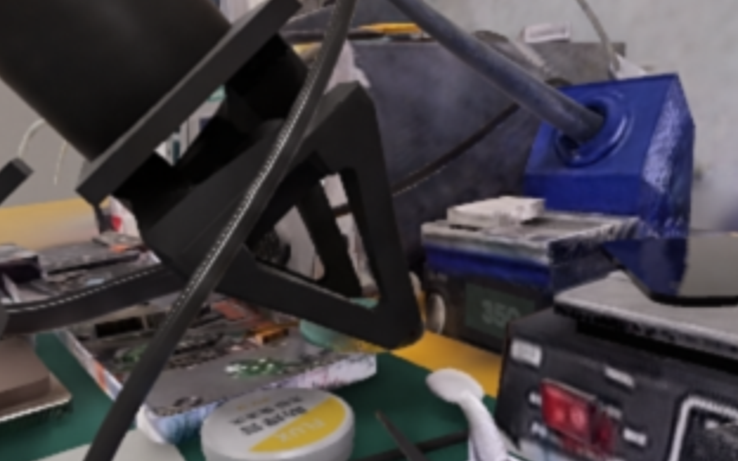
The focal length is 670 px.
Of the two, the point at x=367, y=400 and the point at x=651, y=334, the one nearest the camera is the point at x=651, y=334.
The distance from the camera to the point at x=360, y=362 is 0.263 m.
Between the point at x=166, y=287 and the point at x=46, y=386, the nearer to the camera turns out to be the point at x=46, y=386.
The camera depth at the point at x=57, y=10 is 0.154 m.
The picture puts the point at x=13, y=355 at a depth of 0.276 m.
